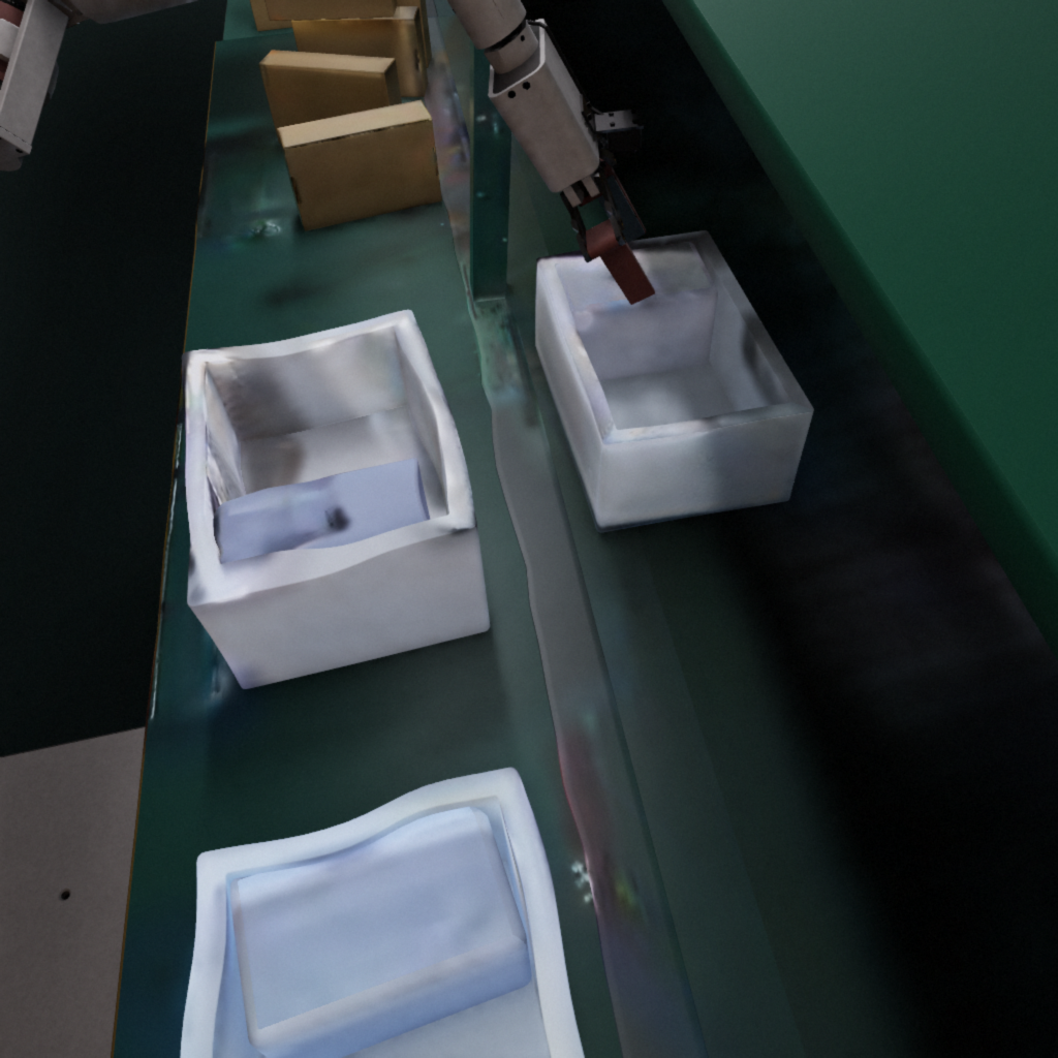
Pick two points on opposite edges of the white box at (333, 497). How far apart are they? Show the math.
Real size ≈ 20.6 cm
Opposite edges: (189, 525), (467, 472)
Size in the image = √((467 - 189)² + (525 - 472)²) = 283 px
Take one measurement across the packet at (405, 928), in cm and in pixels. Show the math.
Real size ≈ 14.8 cm
Opposite edges: (240, 983), (513, 894)
Size in the image = √((513 - 240)² + (983 - 894)²) = 287 px
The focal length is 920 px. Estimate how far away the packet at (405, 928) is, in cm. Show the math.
Depth = focal length × real size / size in the image = 920 × 14.8 / 287 = 47.4 cm
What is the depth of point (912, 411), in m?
0.251
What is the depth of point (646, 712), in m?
0.690
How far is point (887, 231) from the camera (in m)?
0.280
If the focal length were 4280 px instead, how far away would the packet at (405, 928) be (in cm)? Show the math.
Depth = focal length × real size / size in the image = 4280 × 14.8 / 287 = 220.7 cm
